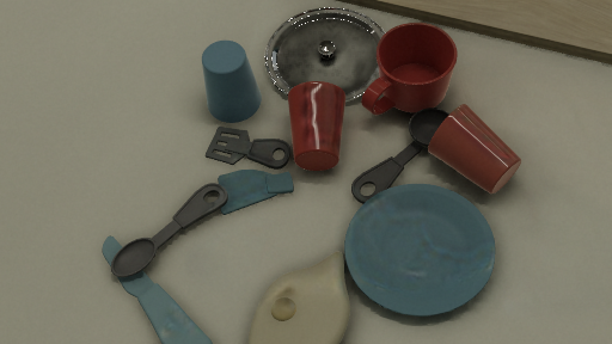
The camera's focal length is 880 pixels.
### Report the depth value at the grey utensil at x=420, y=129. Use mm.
644

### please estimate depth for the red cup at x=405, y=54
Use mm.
671

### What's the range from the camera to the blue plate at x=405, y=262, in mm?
587

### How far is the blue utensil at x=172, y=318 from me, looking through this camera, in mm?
577

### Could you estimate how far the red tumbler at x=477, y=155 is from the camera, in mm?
592

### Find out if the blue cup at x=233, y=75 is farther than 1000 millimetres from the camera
No

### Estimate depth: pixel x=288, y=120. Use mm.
663

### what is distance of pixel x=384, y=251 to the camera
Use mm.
592

